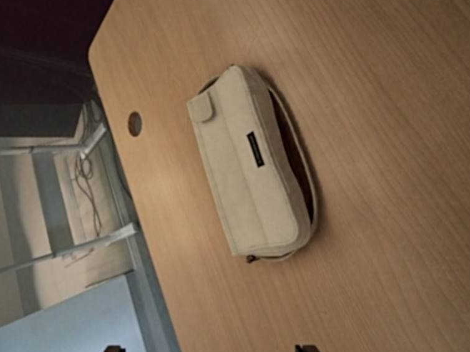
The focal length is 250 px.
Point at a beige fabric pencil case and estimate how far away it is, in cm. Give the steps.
Location: (245, 157)
Edges: (225, 71), (285, 258)
Size in pixels = sqrt((285 - 225)^2 + (258 - 71)^2) = 196 px
Actual size ≈ 22.0 cm
Depth = focal length * actual size / size in pixels = 250 * 22.0 / 196 = 28.1 cm
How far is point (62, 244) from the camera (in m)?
1.65
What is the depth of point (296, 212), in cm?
25.0
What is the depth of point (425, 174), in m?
0.21
